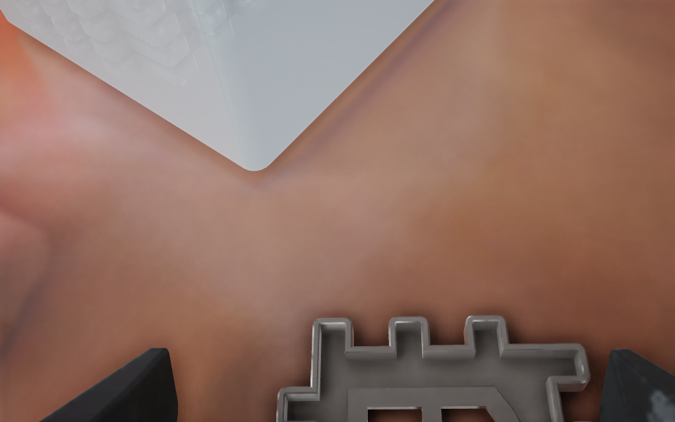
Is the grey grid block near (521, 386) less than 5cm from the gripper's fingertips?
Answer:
Yes
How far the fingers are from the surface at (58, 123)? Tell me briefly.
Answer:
About 10.5cm from the surface at (58, 123).
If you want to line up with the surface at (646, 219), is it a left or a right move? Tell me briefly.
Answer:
For the surface at (646, 219), it's right.
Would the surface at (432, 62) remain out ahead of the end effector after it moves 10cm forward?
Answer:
No
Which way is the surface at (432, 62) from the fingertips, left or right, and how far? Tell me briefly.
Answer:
It comes to 1.2cm right.
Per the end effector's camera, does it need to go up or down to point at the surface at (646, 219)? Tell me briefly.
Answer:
Camera frame says up.
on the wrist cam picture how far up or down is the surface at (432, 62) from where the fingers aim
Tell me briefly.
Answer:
3.1cm up relative to the gripper axis.
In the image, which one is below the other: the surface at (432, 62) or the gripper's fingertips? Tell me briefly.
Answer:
In the image, the gripper's fingertips are below the surface at (432, 62).
